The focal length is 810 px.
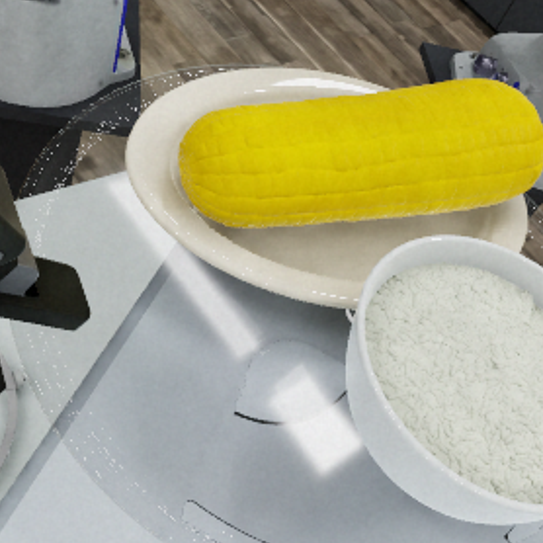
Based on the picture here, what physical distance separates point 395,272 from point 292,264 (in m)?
0.05

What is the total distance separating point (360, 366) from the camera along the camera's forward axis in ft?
0.78

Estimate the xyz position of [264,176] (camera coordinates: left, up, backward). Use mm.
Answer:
(2, 34, -288)

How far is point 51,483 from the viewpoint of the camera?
0.25 meters

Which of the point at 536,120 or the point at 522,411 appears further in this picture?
the point at 536,120

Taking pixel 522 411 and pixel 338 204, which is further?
pixel 338 204

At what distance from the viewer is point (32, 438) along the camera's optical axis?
528 mm

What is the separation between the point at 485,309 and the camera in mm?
273

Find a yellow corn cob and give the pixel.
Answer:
[284,159]

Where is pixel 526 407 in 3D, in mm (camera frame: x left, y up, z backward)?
(-80, -43, -251)

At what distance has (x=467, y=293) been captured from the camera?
27.5cm

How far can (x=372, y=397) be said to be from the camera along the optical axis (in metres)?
0.23

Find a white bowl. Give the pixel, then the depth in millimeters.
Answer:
[413,459], 227 millimeters

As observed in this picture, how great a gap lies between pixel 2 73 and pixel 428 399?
1.792ft

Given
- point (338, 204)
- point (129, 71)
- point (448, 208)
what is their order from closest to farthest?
point (338, 204), point (448, 208), point (129, 71)

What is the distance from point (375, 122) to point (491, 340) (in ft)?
0.32

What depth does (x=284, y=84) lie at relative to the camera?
364mm

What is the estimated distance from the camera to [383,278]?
26.8 centimetres

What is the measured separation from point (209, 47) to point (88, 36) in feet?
4.72
